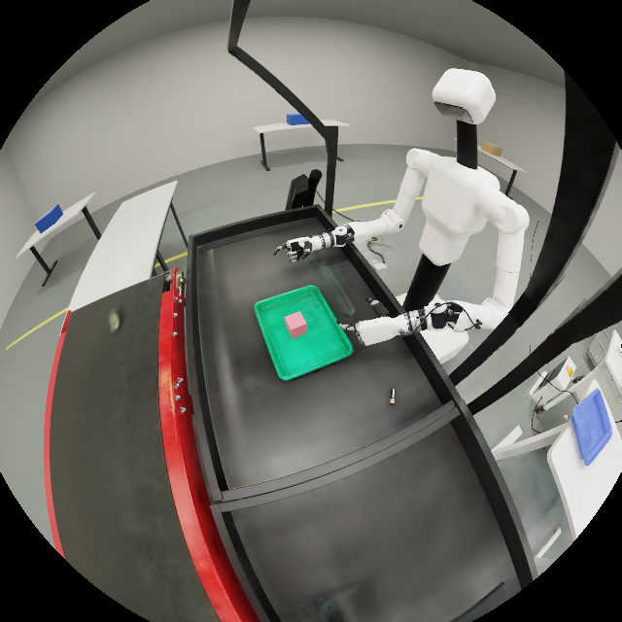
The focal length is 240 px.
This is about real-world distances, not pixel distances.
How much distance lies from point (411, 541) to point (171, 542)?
64.2 cm

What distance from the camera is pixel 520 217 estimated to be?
0.433 metres

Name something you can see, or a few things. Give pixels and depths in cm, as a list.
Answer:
- green tray (328, 335): 84.2 cm
- pink block (297, 326): 79.8 cm

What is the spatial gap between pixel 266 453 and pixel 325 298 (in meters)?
0.602

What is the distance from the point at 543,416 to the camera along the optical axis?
1.099 metres

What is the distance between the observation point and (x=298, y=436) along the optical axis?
2.080ft

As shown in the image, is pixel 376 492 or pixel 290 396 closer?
pixel 376 492

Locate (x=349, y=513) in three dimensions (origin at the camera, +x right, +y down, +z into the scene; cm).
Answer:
(10.4, 55.1, 48.7)

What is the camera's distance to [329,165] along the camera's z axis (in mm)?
1031

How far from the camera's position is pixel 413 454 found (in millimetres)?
581

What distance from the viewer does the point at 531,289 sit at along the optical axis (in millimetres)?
294

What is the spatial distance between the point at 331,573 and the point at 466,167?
122.3cm

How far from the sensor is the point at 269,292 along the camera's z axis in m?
0.978

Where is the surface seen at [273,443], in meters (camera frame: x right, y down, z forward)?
(-0.108, 0.384, 0.621)

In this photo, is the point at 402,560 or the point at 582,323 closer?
the point at 582,323

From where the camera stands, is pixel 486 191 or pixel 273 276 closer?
pixel 486 191

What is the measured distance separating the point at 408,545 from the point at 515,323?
65.0 cm

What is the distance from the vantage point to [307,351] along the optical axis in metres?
0.806
